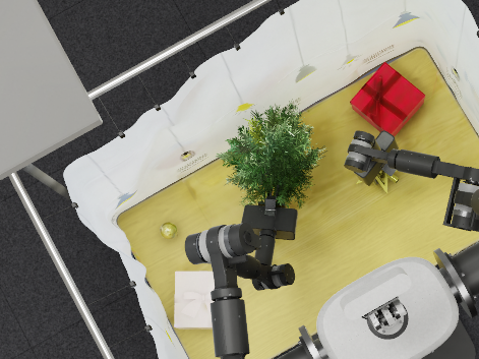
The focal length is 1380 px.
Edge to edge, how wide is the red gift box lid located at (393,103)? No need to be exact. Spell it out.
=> fifteen centimetres
